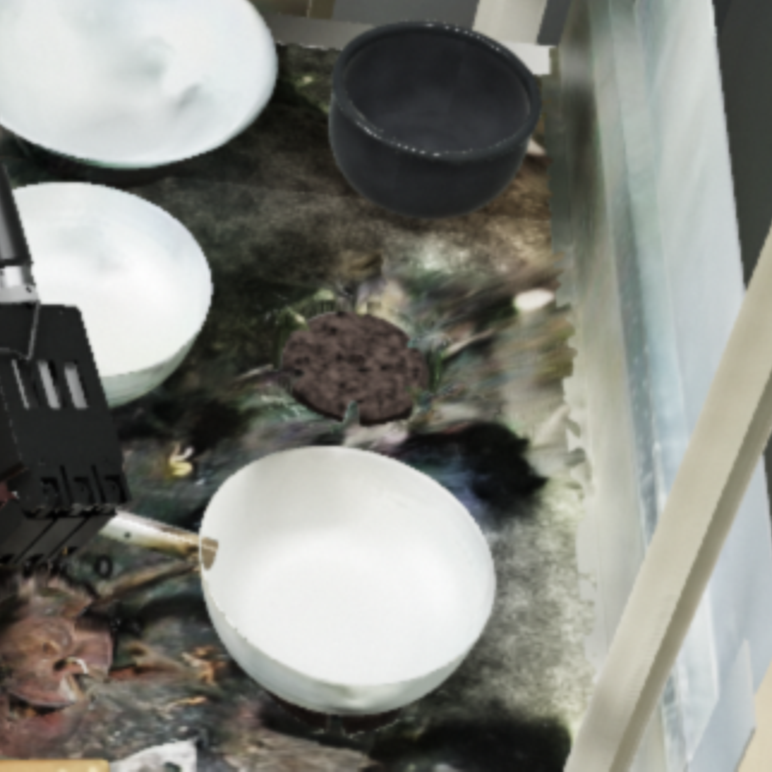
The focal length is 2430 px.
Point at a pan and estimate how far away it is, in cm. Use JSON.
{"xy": [296, 583], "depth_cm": 206.8}
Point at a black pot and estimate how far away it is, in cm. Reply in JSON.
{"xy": [408, 97], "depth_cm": 250.6}
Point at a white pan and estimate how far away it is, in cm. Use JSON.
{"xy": [39, 29], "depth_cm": 249.0}
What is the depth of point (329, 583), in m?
2.071
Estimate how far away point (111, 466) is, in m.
1.809
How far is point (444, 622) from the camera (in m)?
2.035
